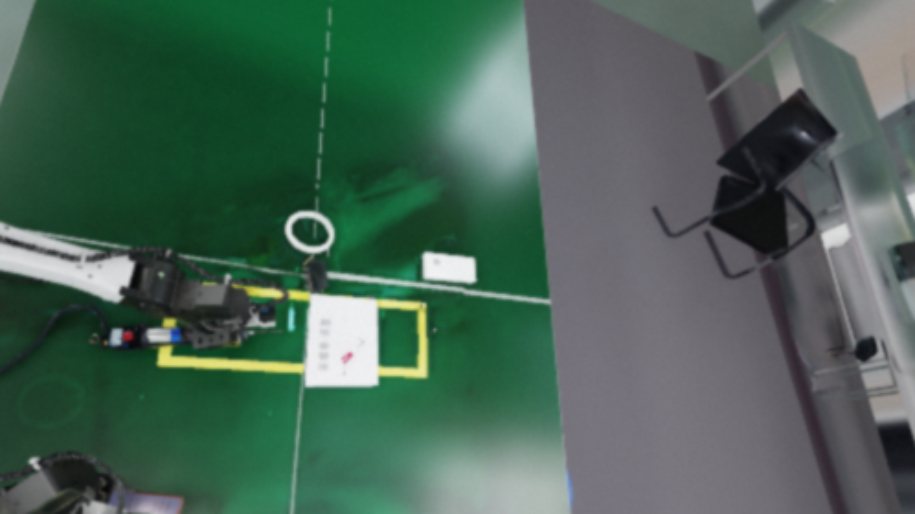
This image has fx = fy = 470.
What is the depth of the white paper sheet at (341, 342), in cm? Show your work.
Real size ≈ 20.3 cm
Endpoints: (341, 297), (341, 385)
Apparent size = 385 - 297 = 88 px
Depth = focal length · real size / apparent size = 470 · 20.3 / 88 = 108.4 cm
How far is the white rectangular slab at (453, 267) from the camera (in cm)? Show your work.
Real size ≈ 14.2 cm
Endpoints: (422, 265), (475, 270)
Apparent size = √((475 - 422)² + (270 - 265)²) = 53 px
Depth = focal length · real size / apparent size = 470 · 14.2 / 53 = 125.9 cm
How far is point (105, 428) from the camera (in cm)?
84.1
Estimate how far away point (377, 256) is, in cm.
117.0
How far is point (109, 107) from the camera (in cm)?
100.4
